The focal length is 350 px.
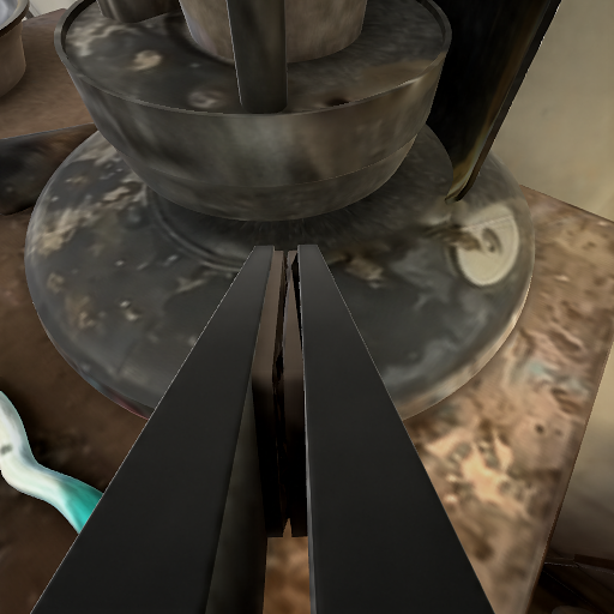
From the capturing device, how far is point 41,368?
0.133m

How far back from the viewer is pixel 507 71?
0.383 ft

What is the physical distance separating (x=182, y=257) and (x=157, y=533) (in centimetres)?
13.0

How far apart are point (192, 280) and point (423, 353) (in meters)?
0.088

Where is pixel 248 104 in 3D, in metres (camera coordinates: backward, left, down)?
(-0.085, 0.014, -0.049)

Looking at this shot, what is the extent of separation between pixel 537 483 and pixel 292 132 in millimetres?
129

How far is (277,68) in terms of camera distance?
3.10 inches

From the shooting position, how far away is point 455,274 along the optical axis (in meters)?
0.135

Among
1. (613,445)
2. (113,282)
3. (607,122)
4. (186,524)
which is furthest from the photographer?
(613,445)

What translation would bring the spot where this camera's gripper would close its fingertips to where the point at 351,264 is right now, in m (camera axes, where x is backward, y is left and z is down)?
(-0.058, -0.022, -0.016)

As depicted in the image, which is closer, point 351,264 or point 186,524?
point 186,524

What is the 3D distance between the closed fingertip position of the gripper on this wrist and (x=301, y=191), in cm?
4.2

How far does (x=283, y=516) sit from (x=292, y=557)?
0.075m

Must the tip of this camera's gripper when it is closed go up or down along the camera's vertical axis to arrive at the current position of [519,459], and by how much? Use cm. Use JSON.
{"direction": "down", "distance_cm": 5.2}

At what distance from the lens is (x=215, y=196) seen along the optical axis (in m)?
0.106

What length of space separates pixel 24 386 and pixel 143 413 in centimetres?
5.1

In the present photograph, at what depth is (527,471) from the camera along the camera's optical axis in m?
0.114

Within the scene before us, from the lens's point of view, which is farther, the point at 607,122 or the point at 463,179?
the point at 607,122

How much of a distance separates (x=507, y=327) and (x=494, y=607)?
0.278 feet

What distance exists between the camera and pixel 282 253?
7.1 cm

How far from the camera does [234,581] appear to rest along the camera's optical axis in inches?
0.89

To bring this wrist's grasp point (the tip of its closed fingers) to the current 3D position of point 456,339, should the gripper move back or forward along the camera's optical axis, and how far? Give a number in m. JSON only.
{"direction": "forward", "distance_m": 0.043}

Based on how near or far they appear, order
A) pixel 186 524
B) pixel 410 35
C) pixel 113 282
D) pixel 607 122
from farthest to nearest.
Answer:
pixel 607 122, pixel 113 282, pixel 410 35, pixel 186 524

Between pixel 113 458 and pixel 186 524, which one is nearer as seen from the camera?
pixel 186 524

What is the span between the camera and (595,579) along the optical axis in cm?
66.0

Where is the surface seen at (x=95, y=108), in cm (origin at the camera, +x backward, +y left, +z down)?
(-9.8, 5.9, -5.5)

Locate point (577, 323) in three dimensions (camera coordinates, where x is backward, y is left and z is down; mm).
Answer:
(-145, -112, 7)
